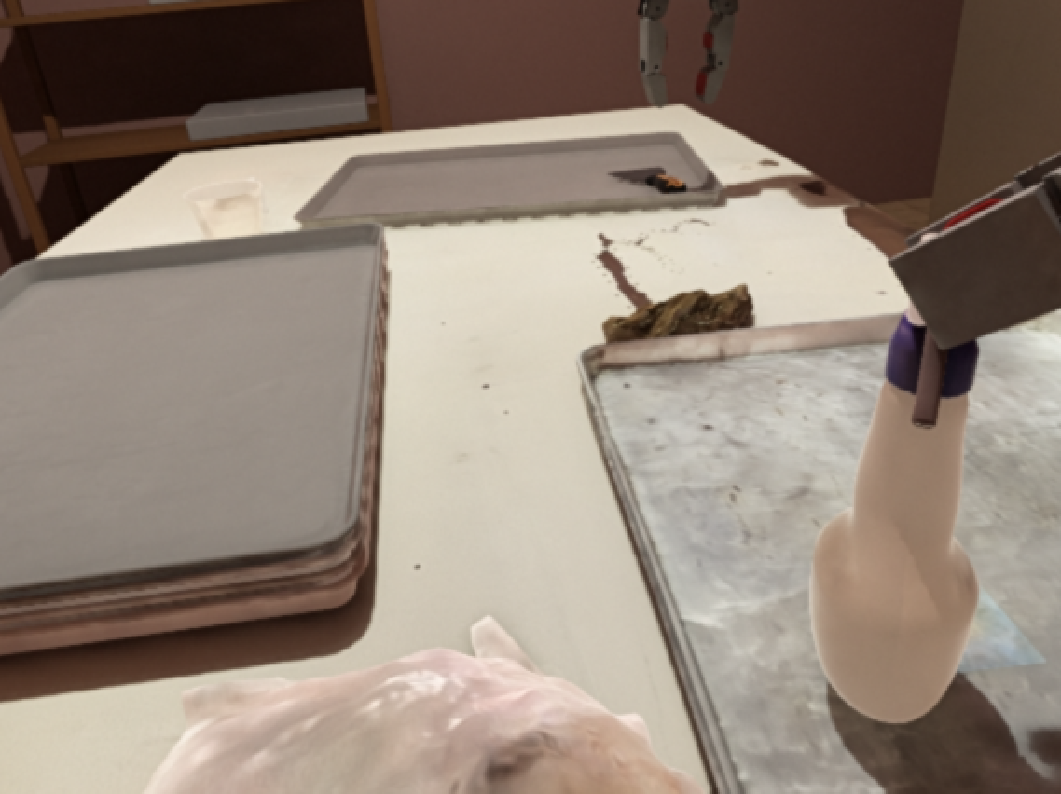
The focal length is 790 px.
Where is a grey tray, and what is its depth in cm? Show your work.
Pixel: (502, 194)
Endpoints: (315, 193), (708, 167)
Size in pixels = √((708 − 315)² + (193 − 167)²) = 394 px
Real size ≈ 68.3 cm
Distance from the camera = focal length × real size / size in pixels = 790 × 68.3 / 394 = 136.9 cm
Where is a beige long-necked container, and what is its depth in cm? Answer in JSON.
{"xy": [910, 556], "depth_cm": 33.8}
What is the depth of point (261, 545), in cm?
49.3
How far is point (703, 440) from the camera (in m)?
0.615
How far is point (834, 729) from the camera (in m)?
0.382
